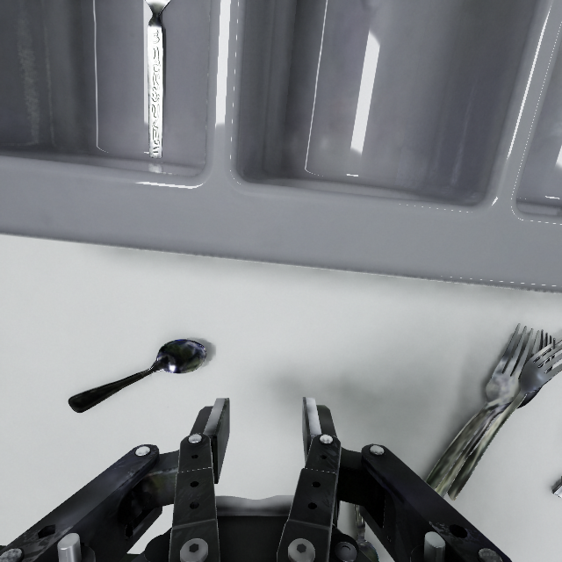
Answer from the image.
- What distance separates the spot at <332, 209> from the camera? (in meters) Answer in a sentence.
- The distance from the camera to the spot at <332, 209> is 0.153 m.
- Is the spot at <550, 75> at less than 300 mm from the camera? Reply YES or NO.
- YES.
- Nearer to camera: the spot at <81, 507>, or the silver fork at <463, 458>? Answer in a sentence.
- Weighing the spot at <81, 507> against the silver fork at <463, 458> for camera distance, the nearer is the spot at <81, 507>.
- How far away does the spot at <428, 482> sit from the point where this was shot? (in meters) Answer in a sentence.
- Seen from the camera, the spot at <428, 482> lies at a depth of 0.315 m.
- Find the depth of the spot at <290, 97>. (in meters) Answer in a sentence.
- The z-distance from the camera to the spot at <290, 97> is 0.215 m.
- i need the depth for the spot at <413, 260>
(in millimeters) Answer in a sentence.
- Relative to the camera, the spot at <413, 260> sits at a depth of 158 mm.
